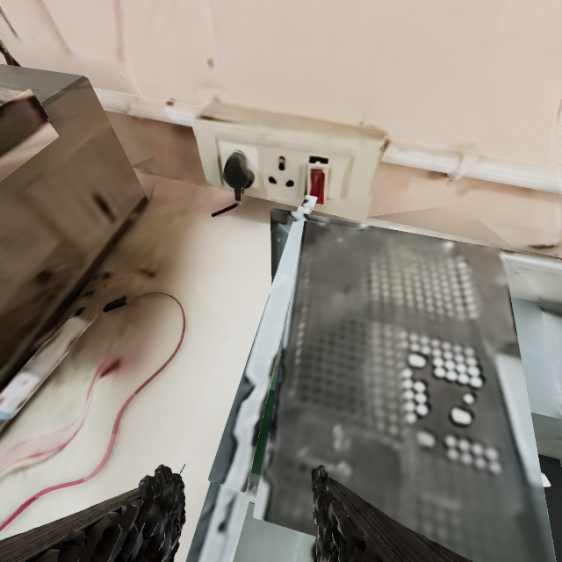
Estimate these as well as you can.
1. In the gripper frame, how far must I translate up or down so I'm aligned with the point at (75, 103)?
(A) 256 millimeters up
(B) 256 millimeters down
A
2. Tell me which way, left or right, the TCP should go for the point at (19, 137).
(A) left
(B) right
A
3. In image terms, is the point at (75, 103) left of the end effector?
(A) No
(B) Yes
B
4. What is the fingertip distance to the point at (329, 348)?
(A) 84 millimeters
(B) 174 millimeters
A
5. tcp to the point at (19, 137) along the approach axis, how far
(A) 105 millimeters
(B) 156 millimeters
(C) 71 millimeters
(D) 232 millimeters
A
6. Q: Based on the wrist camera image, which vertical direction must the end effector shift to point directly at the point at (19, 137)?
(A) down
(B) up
B
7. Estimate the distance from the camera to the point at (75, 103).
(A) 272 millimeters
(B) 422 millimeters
A
